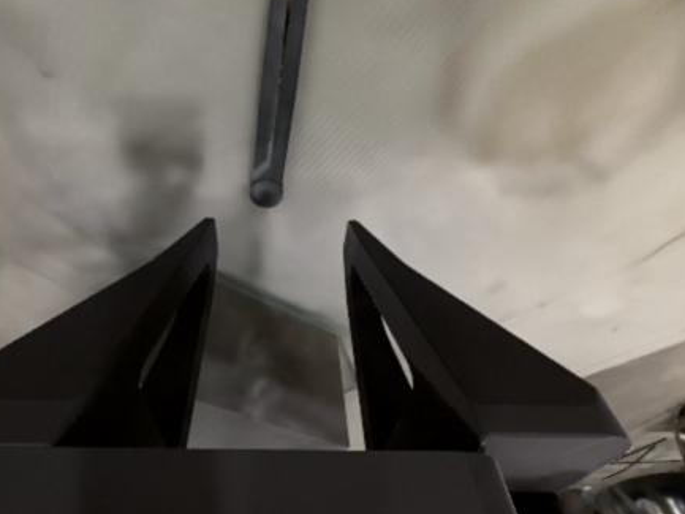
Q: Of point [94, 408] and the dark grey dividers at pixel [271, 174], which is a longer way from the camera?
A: the dark grey dividers at pixel [271, 174]
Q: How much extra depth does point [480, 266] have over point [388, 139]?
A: 9.4 cm
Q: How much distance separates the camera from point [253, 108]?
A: 19.1 cm
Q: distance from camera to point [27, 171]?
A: 19.8 cm
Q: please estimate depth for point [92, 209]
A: 22.5 cm
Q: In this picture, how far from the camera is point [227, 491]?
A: 4.0 cm
